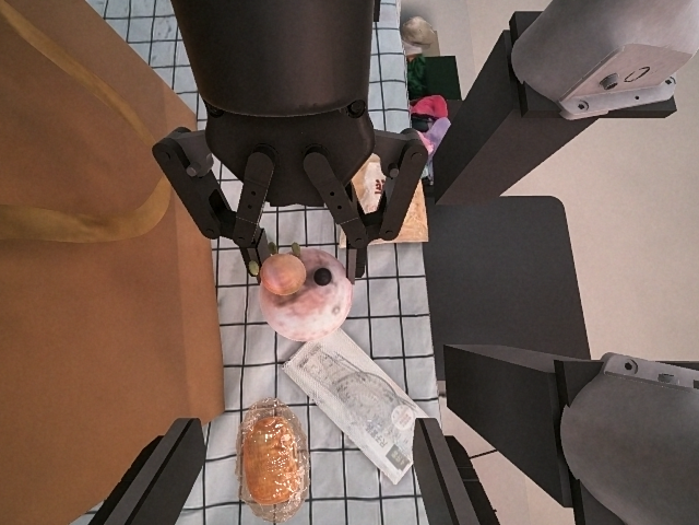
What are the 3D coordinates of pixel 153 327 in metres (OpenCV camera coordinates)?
(-0.173, 0.057, 0.237)

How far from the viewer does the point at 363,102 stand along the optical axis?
0.123 m

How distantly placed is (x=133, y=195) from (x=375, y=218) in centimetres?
21.8

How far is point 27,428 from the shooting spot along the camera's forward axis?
14.2 cm

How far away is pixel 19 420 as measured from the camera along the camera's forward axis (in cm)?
13.9

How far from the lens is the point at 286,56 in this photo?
8.8 cm

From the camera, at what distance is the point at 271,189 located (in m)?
0.148

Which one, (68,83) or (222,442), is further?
(222,442)

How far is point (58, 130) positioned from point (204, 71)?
167 millimetres

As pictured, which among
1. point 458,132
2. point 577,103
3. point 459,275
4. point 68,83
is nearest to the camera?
point 68,83

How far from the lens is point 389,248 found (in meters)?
0.359

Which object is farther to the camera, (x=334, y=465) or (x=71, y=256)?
(x=334, y=465)

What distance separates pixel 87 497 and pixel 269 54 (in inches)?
10.47

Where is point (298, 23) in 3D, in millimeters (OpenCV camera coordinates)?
(-16, -73, 84)

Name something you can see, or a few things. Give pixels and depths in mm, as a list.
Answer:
- bread (264, 432): 273 mm
- pink cupcake (316, 292): 185 mm

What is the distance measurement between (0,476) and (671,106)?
0.742 m

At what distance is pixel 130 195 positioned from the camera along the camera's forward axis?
23.3 cm

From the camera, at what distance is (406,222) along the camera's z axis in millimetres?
341
